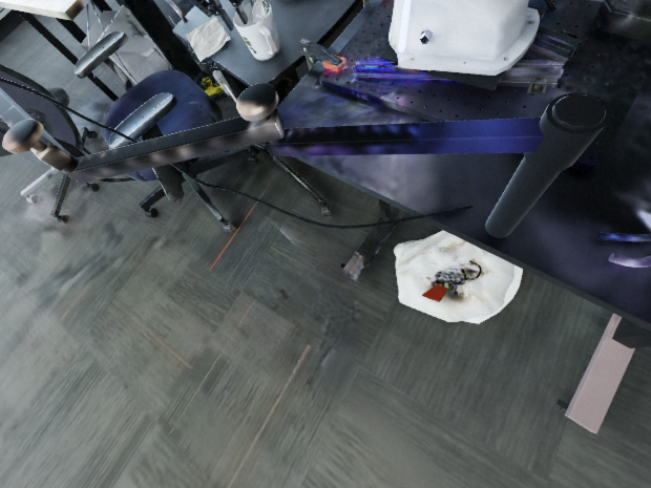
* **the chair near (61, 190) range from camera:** 171 centimetres
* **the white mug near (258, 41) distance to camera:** 70 centimetres
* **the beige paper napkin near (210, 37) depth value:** 84 centimetres
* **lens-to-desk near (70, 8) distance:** 107 centimetres
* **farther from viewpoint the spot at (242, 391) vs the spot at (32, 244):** the spot at (32, 244)
